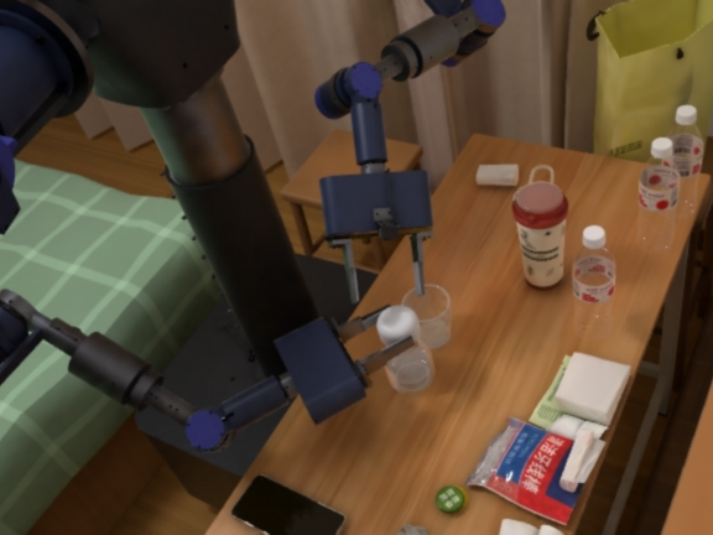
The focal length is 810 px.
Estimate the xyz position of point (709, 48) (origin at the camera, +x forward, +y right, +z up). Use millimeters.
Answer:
(1475, 653, 404)

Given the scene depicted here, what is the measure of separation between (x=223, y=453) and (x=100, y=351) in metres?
0.56

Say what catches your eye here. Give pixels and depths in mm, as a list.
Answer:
- black phone [297,518]: 1158 mm
- green paper sheet [548,415]: 1193 mm
- white tissue pack [586,377]: 1186 mm
- water bottle [588,302]: 1198 mm

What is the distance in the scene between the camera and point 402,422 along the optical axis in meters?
1.24

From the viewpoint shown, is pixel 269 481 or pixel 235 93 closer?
pixel 269 481

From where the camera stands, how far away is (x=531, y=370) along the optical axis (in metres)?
1.26

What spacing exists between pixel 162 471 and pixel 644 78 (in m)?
1.54

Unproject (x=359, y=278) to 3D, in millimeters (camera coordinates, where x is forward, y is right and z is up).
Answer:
(1953, 8, -25)

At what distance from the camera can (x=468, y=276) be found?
4.659 ft

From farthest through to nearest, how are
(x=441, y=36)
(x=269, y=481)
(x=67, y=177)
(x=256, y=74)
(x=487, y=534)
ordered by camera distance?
(x=256, y=74)
(x=67, y=177)
(x=441, y=36)
(x=269, y=481)
(x=487, y=534)

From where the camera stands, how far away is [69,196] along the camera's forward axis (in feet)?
7.32

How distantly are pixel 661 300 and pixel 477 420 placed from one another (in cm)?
36.8

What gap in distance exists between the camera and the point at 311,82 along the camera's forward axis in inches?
101.69

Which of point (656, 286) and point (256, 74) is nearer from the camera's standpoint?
point (656, 286)

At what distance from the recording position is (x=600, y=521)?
182.9cm

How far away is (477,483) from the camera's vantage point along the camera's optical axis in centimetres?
112.9

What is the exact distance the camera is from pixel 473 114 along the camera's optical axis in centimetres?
234.4

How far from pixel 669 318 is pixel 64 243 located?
146.3 cm
